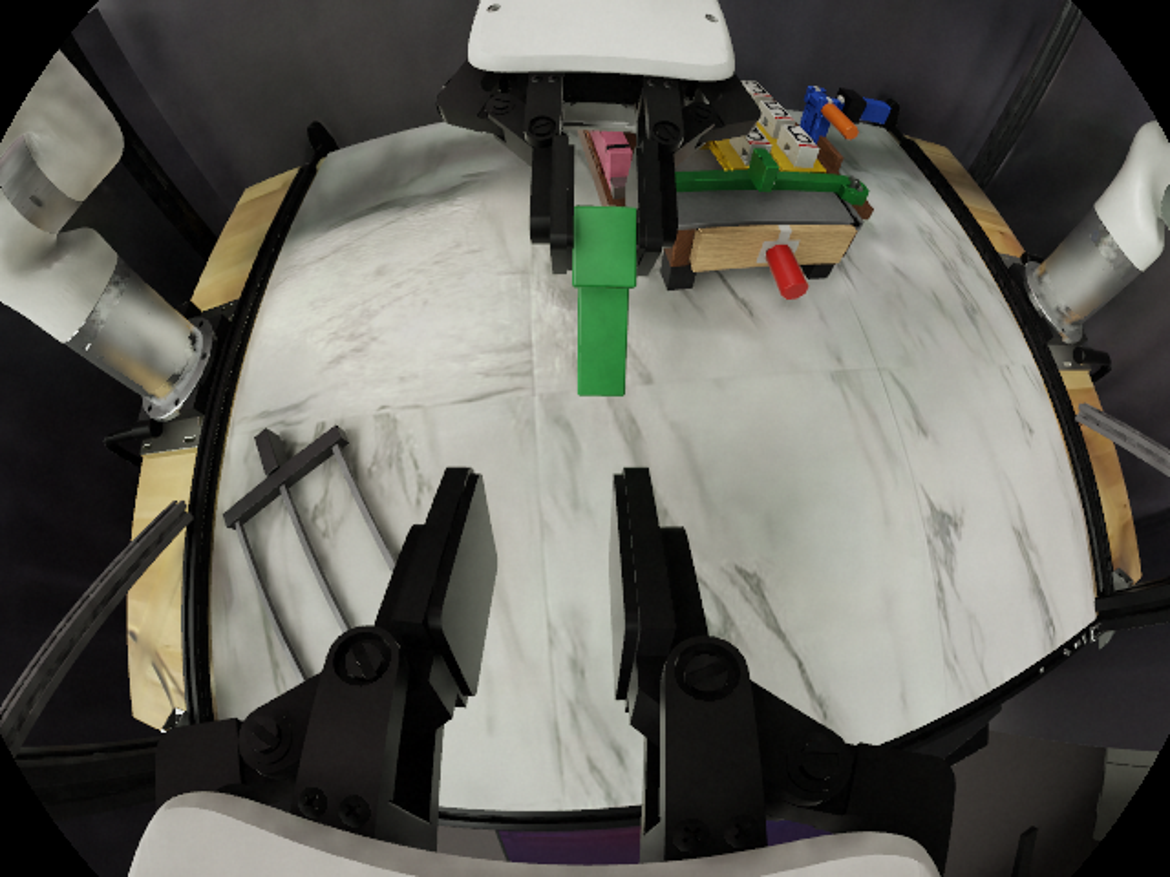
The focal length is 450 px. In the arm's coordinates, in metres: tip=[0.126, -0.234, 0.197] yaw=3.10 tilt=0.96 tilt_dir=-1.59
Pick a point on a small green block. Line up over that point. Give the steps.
Small green block: pixel (602, 333)
Spot straight below the gripper: (585, 575)
Error right in the image ≈ 0.012 m
Error up in the image ≈ 0.063 m
Image right, in the arm's axes = (cos(yaw), sin(yaw)) = (cos(3.10), sin(3.10)) = (-0.999, 0.042)
Image up, in the arm's axes = (-sin(yaw), cos(yaw)) = (-0.042, -0.999)
Move = error right × image right + error up × image up = 0.012 × (-0.999, 0.042) + 0.063 × (-0.042, -0.999) = (-0.015, -0.062) m
New position = tip + move = (0.126, -0.234) + (-0.015, -0.062) = (0.111, -0.296) m
Length of the move = √((-0.015)² + (-0.062)²) = 0.064 m
Lined up to begin with (within 0.02 m)? 0.064 ≥ 0.02, so no
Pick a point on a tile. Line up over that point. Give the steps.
Tile: pixel (790, 143)
Spot straight below the gripper: (585, 575)
Error right in the image ≈ 0.182 m
Error up in the image ≈ 0.325 m
Image right, in the arm's axes = (cos(yaw), sin(yaw)) = (cos(3.10), sin(3.10)) = (-0.999, 0.042)
Image up, in the arm's axes = (-sin(yaw), cos(yaw)) = (-0.042, -0.999)
Move = error right × image right + error up × image up = 0.182 × (-0.999, 0.042) + 0.325 × (-0.042, -0.999) = (-0.195, -0.317) m
New position = tip + move = (0.126, -0.234) + (-0.195, -0.317) = (-0.069, -0.551) m
Length of the move = √((-0.195)² + (-0.317)²) = 0.372 m
Lined up to begin with (within 0.02 m)? 0.372 ≥ 0.02, so no
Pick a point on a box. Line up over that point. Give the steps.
Box: pixel (728, 201)
Spot straight below the gripper: (585, 575)
Error right in the image ≈ 0.115 m
Error up in the image ≈ 0.263 m
Image right, in the arm's axes = (cos(yaw), sin(yaw)) = (cos(3.10), sin(3.10)) = (-0.999, 0.042)
Image up, in the arm's axes = (-sin(yaw), cos(yaw)) = (-0.042, -0.999)
Move = error right × image right + error up × image up = 0.115 × (-0.999, 0.042) + 0.263 × (-0.042, -0.999) = (-0.126, -0.258) m
New position = tip + move = (0.126, -0.234) + (-0.126, -0.258) = (0.000, -0.492) m
Length of the move = √((-0.126)² + (-0.258)²) = 0.287 m
Lined up to begin with (within 0.02 m)? 0.287 ≥ 0.02, so no
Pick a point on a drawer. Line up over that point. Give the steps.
Drawer: pixel (733, 245)
Spot straight below the gripper: (585, 575)
Error right in the image ≈ 0.116 m
Error up in the image ≈ 0.228 m
Image right, in the arm's axes = (cos(yaw), sin(yaw)) = (cos(3.10), sin(3.10)) = (-0.999, 0.042)
Image up, in the arm's axes = (-sin(yaw), cos(yaw)) = (-0.042, -0.999)
Move = error right × image right + error up × image up = 0.116 × (-0.999, 0.042) + 0.228 × (-0.042, -0.999) = (-0.125, -0.223) m
New position = tip + move = (0.126, -0.234) + (-0.125, -0.223) = (0.001, -0.457) m
Length of the move = √((-0.125)² + (-0.223)²) = 0.256 m
Lined up to begin with (within 0.02 m)? 0.256 ≥ 0.02, so no
